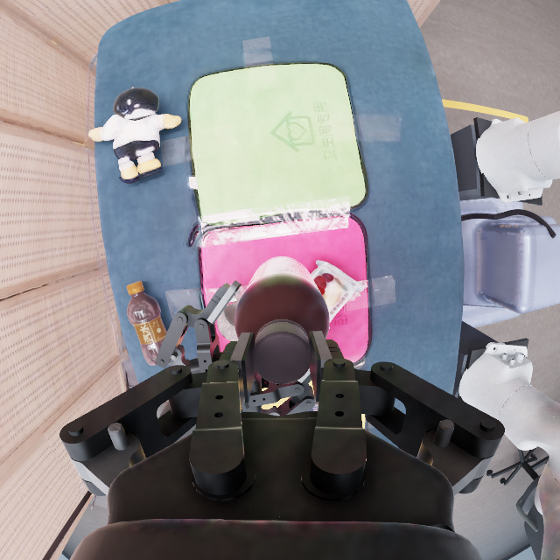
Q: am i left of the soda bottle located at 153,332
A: No.
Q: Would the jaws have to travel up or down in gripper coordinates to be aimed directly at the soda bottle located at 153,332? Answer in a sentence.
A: For pointing at the soda bottle located at 153,332, the required vertical shift in the gripper's frame is down.
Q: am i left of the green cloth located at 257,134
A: No.
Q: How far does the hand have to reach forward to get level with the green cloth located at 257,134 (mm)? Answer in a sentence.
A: Projected onto the approach axis, the distance from the fingertips to the green cloth located at 257,134 comes to 351 millimeters.
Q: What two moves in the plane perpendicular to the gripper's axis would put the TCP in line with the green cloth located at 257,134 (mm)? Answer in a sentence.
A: The alignment correction needed for the green cloth located at 257,134 in the end effector's frame is 44 millimeters to the left and 230 millimeters up.
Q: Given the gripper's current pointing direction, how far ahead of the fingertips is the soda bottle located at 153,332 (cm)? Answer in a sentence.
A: For the fingertips to be even with the soda bottle located at 153,332, the arm must advance 29.9 centimeters.
